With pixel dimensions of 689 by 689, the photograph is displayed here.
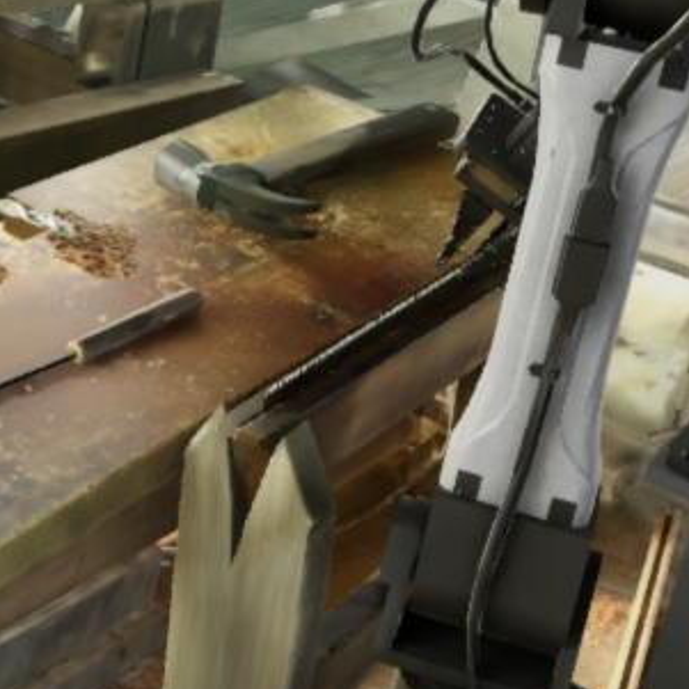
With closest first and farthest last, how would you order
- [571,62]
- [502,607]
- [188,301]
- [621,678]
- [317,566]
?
[571,62]
[502,607]
[317,566]
[188,301]
[621,678]

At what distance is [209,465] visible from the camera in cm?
100.2

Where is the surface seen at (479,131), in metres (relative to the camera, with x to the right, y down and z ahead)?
(0.080, -0.126, 0.961)

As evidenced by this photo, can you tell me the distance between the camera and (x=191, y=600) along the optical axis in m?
1.045

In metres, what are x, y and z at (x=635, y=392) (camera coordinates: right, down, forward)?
(0.428, 0.069, 2.451)

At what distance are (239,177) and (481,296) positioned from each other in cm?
21.2

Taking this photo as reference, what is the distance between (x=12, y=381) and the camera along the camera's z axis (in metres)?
1.007

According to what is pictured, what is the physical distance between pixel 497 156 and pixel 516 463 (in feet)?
1.086

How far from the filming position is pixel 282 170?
130.8 centimetres

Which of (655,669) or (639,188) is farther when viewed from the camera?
(655,669)

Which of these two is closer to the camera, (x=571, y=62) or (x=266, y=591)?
(x=571, y=62)

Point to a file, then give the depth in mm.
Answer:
[177, 301], 1108 mm

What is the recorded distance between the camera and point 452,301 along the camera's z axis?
3.942 ft

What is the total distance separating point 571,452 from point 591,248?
3.48 inches

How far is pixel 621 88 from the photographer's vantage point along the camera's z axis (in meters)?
0.616

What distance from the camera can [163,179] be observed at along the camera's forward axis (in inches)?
50.64

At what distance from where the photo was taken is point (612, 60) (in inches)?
24.60

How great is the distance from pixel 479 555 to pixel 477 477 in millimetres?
32
